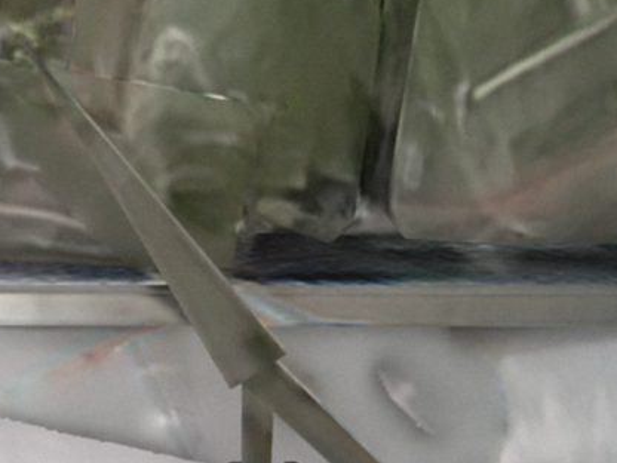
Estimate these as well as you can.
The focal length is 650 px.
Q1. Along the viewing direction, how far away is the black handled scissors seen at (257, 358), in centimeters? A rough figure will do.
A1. 12cm

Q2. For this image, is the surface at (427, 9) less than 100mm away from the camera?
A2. no

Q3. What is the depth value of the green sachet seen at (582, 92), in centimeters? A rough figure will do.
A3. 18cm

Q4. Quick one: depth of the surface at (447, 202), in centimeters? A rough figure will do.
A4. 19cm

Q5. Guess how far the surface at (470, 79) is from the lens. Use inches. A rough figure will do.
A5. 7in

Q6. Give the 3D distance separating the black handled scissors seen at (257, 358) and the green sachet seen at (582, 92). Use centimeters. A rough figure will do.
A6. 12cm

